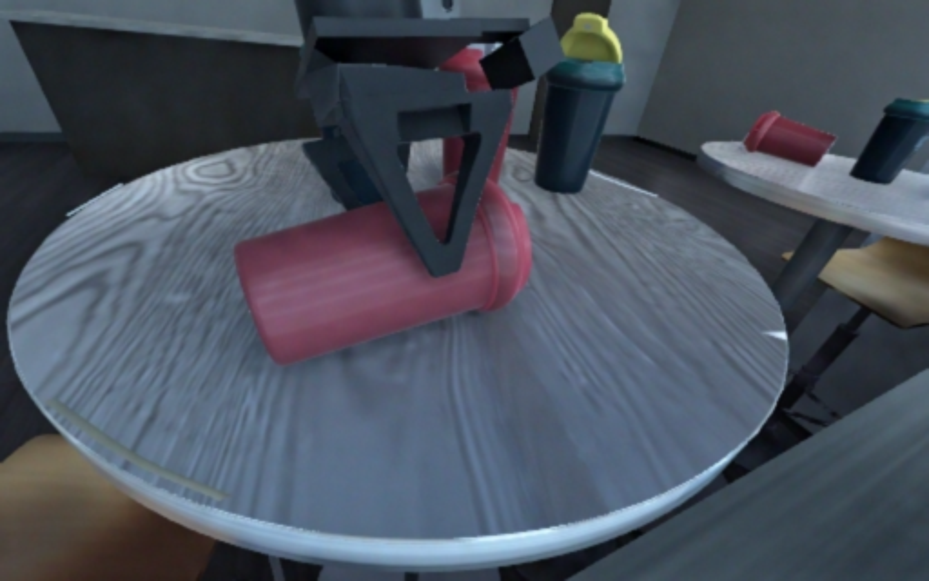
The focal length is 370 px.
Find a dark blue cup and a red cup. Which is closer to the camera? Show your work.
Dark blue cup: pixel (597, 86), depth ≈ 37.5 cm
Red cup: pixel (773, 138), depth ≈ 78.6 cm
Compare the depths: 37.5 < 78.6
Closer to the camera: dark blue cup
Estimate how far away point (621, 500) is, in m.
0.153
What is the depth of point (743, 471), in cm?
137.0
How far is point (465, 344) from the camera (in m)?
0.220
